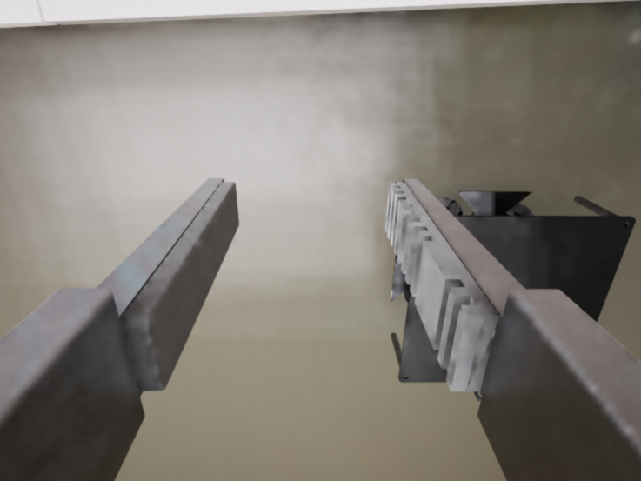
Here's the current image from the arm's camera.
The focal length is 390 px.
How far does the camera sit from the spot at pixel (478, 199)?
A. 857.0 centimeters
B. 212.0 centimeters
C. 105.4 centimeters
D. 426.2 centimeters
C
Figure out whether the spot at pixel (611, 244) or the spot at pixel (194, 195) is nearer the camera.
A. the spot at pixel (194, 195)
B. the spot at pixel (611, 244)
A
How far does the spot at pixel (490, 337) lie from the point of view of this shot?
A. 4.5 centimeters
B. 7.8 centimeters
A
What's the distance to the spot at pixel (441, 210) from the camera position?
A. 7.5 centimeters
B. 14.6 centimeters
A
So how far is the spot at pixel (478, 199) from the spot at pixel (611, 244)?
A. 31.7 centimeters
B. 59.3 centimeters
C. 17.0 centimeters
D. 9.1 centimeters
A
